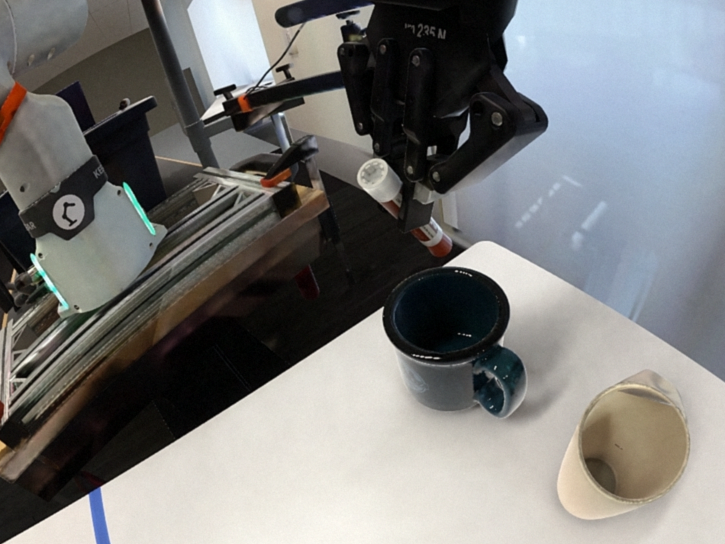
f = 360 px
1. Compute the depth of the dark mug @ (x=440, y=339) in camera coordinates. Use inches. Answer in a sentence.
The distance between the lens and the dark mug @ (x=440, y=339) is 13.9 inches.
2. I'd like to know the distance between the marker @ (x=378, y=174) and the beige cup @ (x=616, y=436). Use inches. Answer in a sentence.
The marker @ (x=378, y=174) and the beige cup @ (x=616, y=436) sit about 10.2 inches from each other.
3. which one closer to camera, the marker @ (x=378, y=174) or the point at (x=394, y=1)? Answer in a sentence.
The marker @ (x=378, y=174) and the point at (x=394, y=1) differ in depth, and the closer of them is the point at (x=394, y=1).
